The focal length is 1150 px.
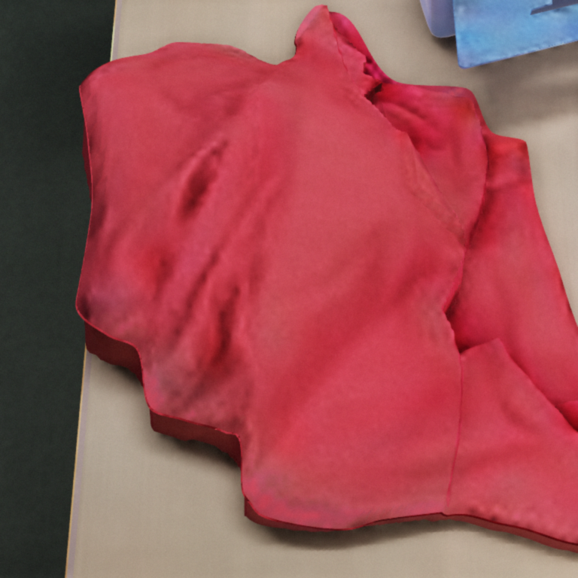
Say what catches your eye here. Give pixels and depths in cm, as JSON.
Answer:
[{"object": "red cloth", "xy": [289, 199], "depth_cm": 50.9}]

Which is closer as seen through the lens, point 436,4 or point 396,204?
point 396,204

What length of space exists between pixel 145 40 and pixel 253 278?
18.9cm

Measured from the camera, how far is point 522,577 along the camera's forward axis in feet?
1.651

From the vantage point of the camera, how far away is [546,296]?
544 millimetres

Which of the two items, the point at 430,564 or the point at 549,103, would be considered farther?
the point at 549,103

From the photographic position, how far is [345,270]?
1.652 ft

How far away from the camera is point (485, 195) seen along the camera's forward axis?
0.561m

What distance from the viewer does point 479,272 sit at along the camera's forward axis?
542mm

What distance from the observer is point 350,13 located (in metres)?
0.619

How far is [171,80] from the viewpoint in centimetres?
55.4

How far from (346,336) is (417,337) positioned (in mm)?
31

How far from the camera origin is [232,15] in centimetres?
62.7

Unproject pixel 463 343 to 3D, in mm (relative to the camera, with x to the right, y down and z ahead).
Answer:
(80, 25, 523)

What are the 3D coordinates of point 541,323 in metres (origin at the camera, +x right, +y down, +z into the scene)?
(0.118, 0.016, 0.539)

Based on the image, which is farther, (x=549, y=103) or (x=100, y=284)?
(x=549, y=103)

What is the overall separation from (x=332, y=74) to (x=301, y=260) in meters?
0.123

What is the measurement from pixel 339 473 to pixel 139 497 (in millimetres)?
101
